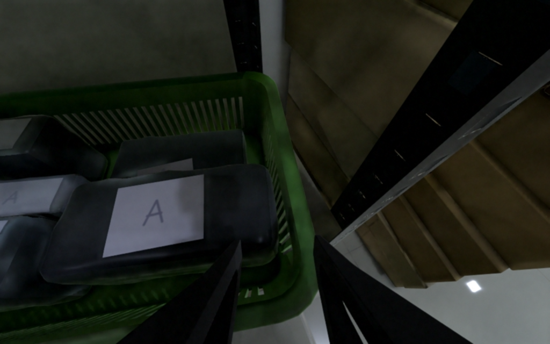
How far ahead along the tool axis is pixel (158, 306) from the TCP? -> 1.3 inches.
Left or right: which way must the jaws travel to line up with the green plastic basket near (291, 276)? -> Right.
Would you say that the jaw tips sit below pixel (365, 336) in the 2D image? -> No.
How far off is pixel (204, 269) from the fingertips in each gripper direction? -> Left: 2.5 inches; down: 2.8 inches; forward: 1.8 inches.
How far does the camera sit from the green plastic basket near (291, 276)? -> 5.9 inches.
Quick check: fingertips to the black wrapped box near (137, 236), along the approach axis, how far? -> 1.4 inches.
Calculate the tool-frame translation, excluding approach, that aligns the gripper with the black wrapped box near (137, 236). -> Left: 4.2 inches; down: 1.0 inches.
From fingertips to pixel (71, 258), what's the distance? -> 6.2 inches.
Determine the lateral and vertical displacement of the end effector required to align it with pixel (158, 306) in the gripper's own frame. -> Left: 4.2 inches; down: 4.0 inches.
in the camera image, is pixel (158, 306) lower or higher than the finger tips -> Lower.
